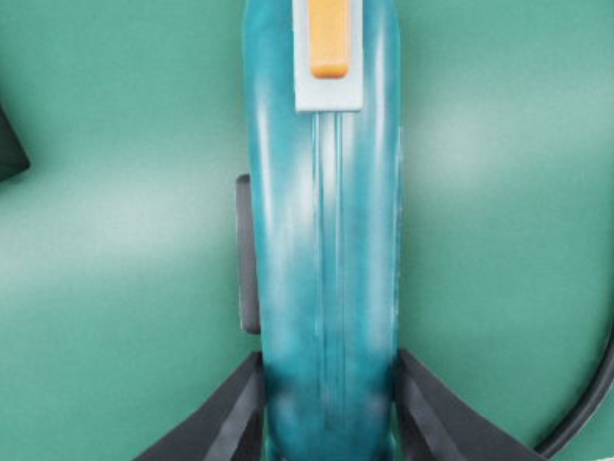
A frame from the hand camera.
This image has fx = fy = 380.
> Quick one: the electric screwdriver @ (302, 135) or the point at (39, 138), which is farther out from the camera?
point at (39, 138)
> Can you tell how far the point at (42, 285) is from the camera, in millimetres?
129
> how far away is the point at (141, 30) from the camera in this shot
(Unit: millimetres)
125
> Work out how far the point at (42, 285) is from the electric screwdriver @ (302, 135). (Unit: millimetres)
104
